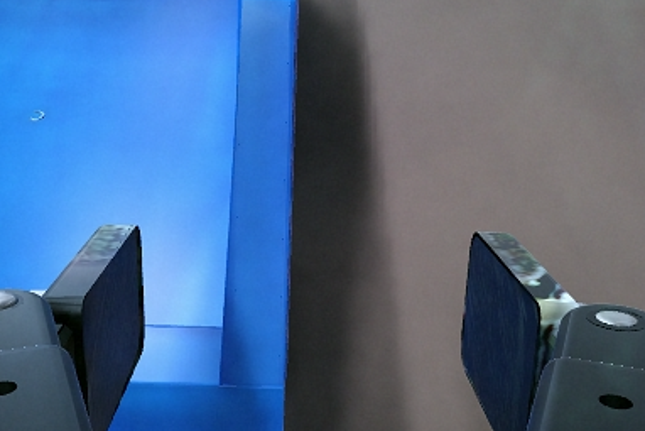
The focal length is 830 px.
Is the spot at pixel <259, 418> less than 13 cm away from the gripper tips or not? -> yep
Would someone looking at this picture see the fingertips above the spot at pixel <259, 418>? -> yep
